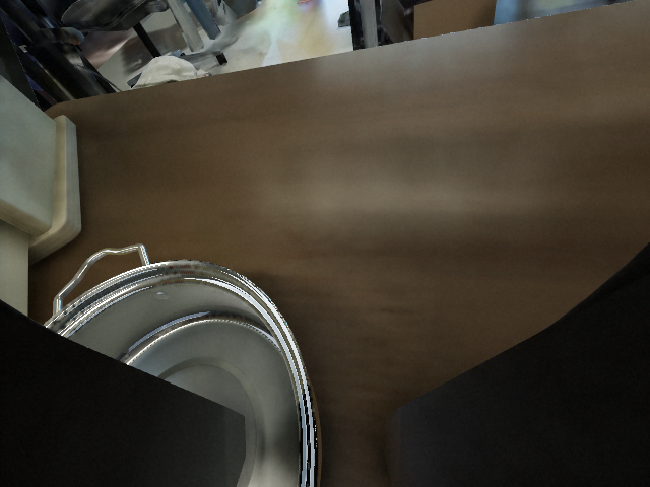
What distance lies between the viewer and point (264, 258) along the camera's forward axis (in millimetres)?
120

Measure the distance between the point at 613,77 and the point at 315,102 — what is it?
14.1cm

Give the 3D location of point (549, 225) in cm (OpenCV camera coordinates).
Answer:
(7.7, -0.6, 9.8)

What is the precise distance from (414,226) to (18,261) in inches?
7.12

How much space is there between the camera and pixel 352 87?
0.171 m

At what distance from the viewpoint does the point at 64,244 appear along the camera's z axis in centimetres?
15.4

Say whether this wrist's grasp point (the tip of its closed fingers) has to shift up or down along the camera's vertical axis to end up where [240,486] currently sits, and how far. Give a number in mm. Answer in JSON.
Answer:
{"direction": "down", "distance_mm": 17}

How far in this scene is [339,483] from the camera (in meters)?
0.075

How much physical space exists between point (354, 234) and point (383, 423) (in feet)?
0.211

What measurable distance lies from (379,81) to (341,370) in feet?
0.517

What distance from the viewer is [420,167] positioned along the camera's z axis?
0.125m

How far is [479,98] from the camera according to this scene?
140mm

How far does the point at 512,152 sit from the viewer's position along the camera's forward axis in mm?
118

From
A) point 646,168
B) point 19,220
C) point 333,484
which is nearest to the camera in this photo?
point 333,484

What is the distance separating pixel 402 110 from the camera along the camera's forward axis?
5.86 inches

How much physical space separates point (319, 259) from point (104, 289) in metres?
0.072

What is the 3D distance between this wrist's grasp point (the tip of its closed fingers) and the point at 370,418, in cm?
1.7

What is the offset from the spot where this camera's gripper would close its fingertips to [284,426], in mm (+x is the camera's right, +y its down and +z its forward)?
(-9, 4, 9)

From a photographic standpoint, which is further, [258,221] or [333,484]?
[258,221]

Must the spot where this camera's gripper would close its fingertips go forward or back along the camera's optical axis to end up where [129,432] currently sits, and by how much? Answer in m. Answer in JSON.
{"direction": "back", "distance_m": 0.042}

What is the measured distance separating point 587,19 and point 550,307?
0.169 metres

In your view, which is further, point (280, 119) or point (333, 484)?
point (280, 119)

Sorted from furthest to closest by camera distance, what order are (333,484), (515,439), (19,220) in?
(19,220)
(333,484)
(515,439)

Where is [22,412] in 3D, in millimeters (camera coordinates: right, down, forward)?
(-23, 13, 22)

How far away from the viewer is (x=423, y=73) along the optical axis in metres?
0.162

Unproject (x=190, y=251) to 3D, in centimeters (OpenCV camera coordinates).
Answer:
(-6.2, 0.4, 13.2)

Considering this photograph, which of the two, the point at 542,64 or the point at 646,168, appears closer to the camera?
the point at 646,168
